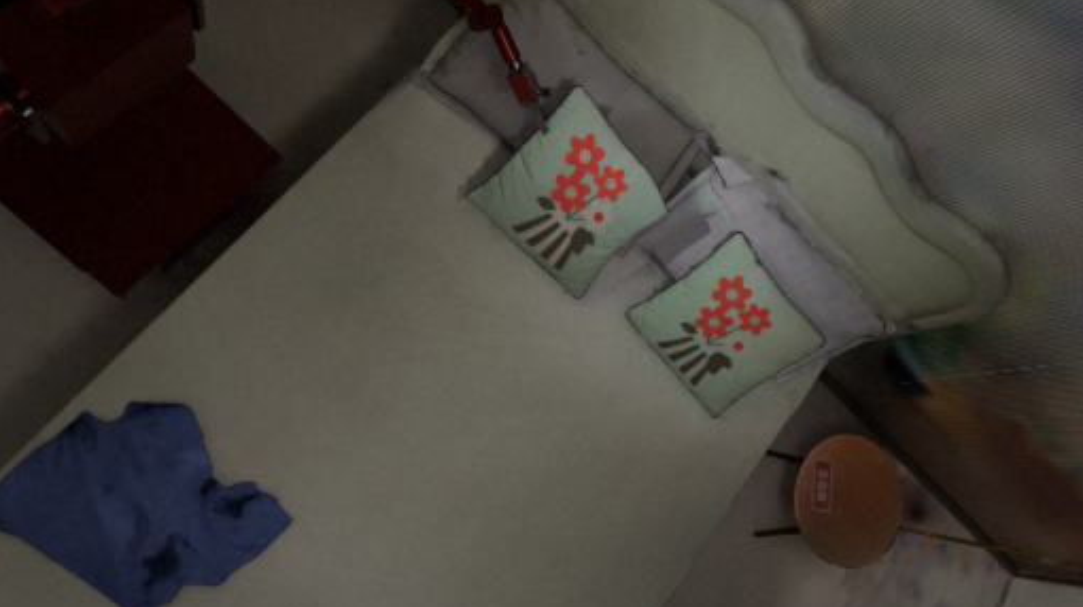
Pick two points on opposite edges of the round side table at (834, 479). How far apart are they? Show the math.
Physical span ≈ 42.4 cm
Opposite edges: (822, 560), (841, 435)
Span in the image = √((841 − 822)² + (560 − 435)²) = 126 px
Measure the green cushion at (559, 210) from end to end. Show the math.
Physical span ≈ 39.0 cm
Opposite edges: (520, 250), (626, 146)
Span in the image = √((626 − 520)² + (250 − 146)²) = 148 px
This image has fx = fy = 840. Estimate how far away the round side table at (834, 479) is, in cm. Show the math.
Depth = focal length × physical span ÷ span in the image = 840 × 42.4 ÷ 126 = 282.7 cm
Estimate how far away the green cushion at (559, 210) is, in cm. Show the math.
Depth = focal length × physical span ÷ span in the image = 840 × 39.0 ÷ 148 = 221.4 cm
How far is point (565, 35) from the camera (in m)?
2.232
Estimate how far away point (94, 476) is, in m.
1.828
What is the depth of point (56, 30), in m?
1.468
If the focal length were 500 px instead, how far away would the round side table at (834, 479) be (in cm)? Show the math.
Depth = focal length × physical span ÷ span in the image = 500 × 42.4 ÷ 126 = 168.3 cm
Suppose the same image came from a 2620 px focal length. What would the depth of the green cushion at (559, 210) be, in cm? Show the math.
Depth = focal length × physical span ÷ span in the image = 2620 × 39.0 ÷ 148 = 690.4 cm
